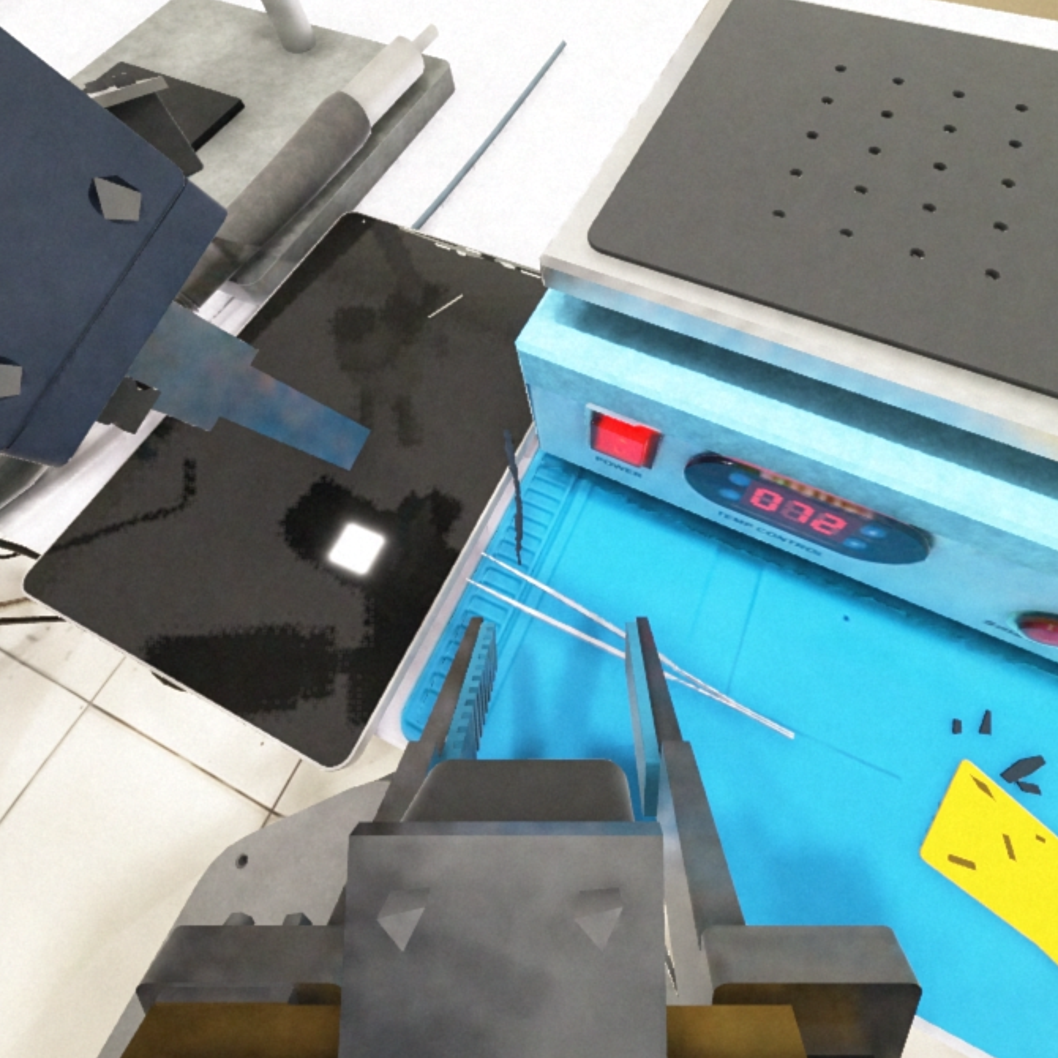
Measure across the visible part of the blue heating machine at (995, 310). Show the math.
Real size ≈ 18.6 cm
Edge pixels: (937, 612), (1047, 47)
Size in the image = √((1047 − 937)² + (612 − 47)²) = 576 px
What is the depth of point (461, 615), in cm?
20.6
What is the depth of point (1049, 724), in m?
0.184
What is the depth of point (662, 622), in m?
0.203
